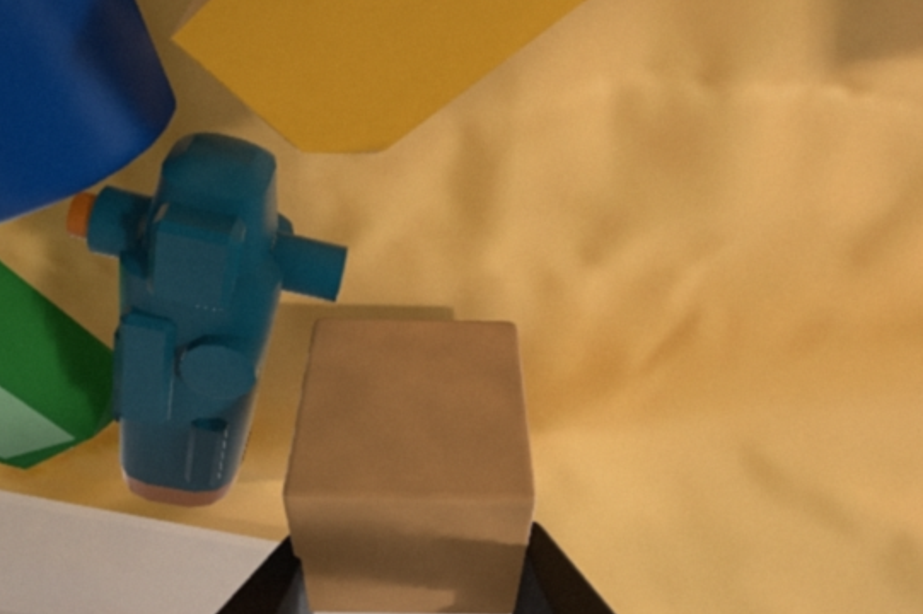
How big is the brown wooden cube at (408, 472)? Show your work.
Physical size: about 4.0 cm
Edge pixels: (406, 613), (412, 318)
Apparent size = sqrt((412 - 406)^2 + (613 - 318)^2) = 295 px
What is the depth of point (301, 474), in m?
0.088
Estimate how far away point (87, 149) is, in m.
0.084
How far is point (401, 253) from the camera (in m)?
0.111
